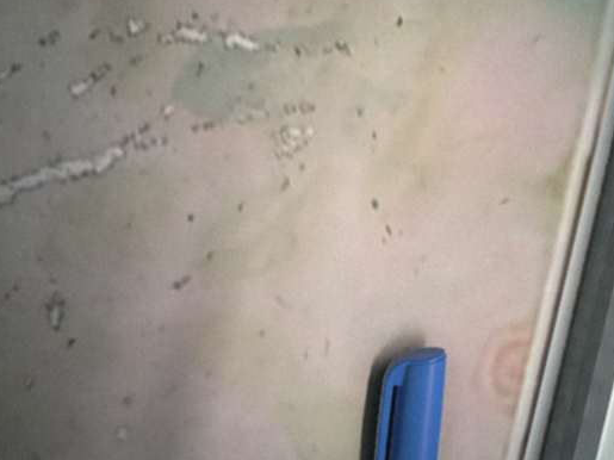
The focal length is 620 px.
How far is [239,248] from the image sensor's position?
0.164 meters

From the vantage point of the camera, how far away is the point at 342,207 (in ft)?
0.558

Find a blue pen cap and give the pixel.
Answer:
(421, 420)

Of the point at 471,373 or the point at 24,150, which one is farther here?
the point at 471,373

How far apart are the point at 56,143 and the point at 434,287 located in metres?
0.108

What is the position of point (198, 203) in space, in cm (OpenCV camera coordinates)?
(-2.7, -0.7, 16.0)

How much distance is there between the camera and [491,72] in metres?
0.176

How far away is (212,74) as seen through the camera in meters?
0.157

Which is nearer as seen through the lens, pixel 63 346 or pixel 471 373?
pixel 63 346

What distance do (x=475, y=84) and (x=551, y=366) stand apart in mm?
105

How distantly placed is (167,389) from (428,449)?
0.236 ft

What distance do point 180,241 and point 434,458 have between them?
9.1 cm

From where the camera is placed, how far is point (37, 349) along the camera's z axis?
0.155m

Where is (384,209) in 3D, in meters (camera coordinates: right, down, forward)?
(0.022, -0.006, 0.173)

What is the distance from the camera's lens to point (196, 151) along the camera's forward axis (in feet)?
0.519

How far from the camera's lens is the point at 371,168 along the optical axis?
171mm

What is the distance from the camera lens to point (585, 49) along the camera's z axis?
0.604 feet

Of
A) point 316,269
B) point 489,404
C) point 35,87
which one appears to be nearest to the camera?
point 35,87
